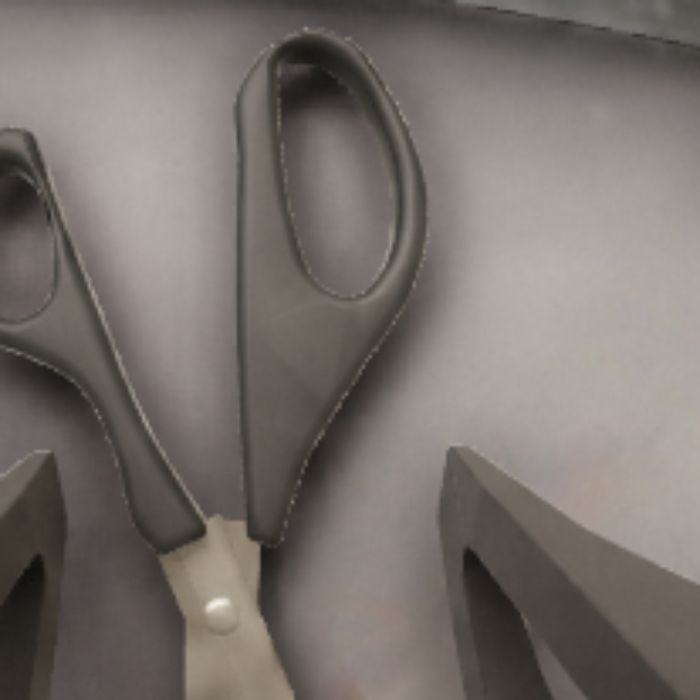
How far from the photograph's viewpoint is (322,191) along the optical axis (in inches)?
5.41

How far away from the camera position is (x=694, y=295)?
144mm

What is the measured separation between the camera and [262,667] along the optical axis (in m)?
0.117

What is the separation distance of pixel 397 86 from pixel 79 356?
7.2cm

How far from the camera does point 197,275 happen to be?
0.435 feet

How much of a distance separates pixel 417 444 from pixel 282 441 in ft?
0.083

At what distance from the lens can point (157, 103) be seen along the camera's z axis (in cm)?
13.6

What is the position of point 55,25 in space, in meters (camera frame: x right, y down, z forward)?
(-0.052, -0.057, 0.135)

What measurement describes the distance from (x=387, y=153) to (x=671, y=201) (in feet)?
0.183

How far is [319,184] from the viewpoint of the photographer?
0.137 m

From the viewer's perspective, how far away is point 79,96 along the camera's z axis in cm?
13.4

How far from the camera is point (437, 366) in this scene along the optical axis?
136 mm

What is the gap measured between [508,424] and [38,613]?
7.8 cm

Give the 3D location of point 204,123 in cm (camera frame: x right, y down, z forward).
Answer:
(-2.4, -3.8, 13.6)
